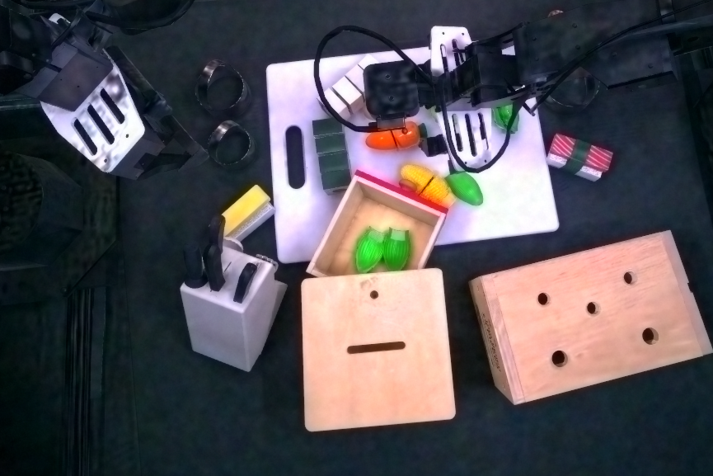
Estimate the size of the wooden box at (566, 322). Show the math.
Real size ≈ 21.9 cm
Edge pixels: (484, 344), (689, 290)
Size in the image = √((689 − 484)² + (344 − 290)²) = 212 px
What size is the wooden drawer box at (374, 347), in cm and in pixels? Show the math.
Real size ≈ 15.1 cm
Edge pixels: (368, 273), (381, 425)
Size in the image = √((381 − 368)² + (425 − 273)²) = 153 px
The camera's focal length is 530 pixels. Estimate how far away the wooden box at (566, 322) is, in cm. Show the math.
Distance = focal length × real size ÷ size in the image = 530 × 21.9 ÷ 212 = 54.8 cm
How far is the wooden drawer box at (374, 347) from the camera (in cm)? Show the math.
Distance = focal length × real size ÷ size in the image = 530 × 15.1 ÷ 153 = 52.3 cm
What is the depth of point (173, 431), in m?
0.628
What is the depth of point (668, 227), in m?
0.685
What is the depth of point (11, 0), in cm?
32.8
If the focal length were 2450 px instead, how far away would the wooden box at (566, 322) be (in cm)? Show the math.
Distance = focal length × real size ÷ size in the image = 2450 × 21.9 ÷ 212 = 253.1 cm
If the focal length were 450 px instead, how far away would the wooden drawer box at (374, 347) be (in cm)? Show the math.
Distance = focal length × real size ÷ size in the image = 450 × 15.1 ÷ 153 = 44.4 cm
